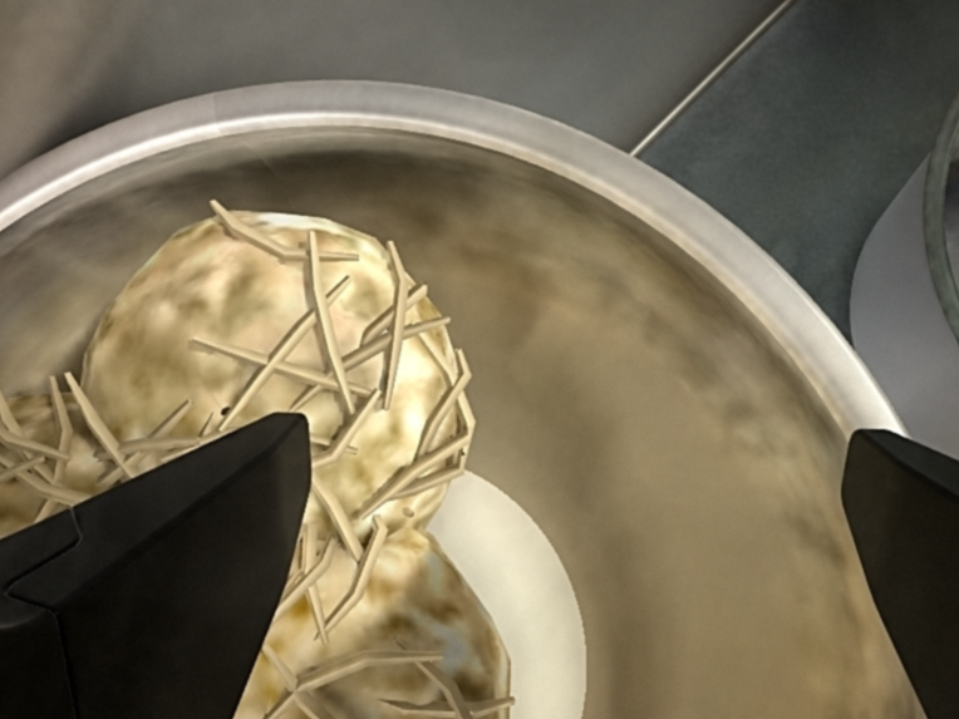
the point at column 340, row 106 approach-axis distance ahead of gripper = 7.6 centimeters
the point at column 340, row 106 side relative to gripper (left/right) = left
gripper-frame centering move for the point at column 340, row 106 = 4.3 centimeters to the left / 3.5 centimeters up
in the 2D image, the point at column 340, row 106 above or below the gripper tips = above
